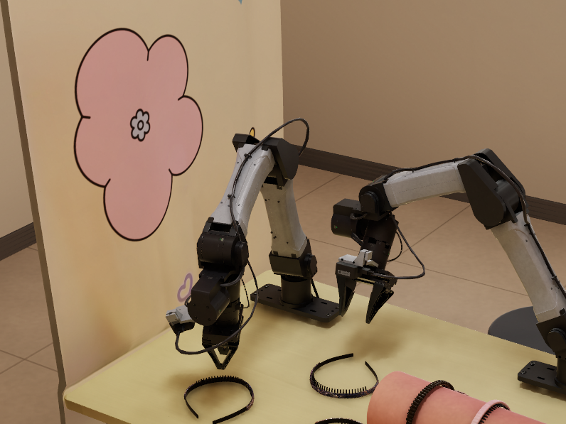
**Question:** Q: distance between the beaded headband at (347, 420) and the spot at (263, 388)? (in feet)
**Answer:** It comes to 0.7 feet.

**Question:** What's the depth to the beaded headband at (347, 420)? (in feet)
**Answer:** The depth is 7.8 feet.

**Question:** the depth at the black headband at (427, 388)? (in feet)
**Answer:** 6.9 feet or so.

**Question:** what is distance of the dark glitter headband at (345, 395) to the camera
(in feet)
**Answer:** 8.1 feet from the camera.

**Question:** Which is nearer to the camera, would you say: the spot at (367, 402) or the light pink headband at (494, 403)?
**Answer:** The light pink headband at (494, 403) is closer to the camera.

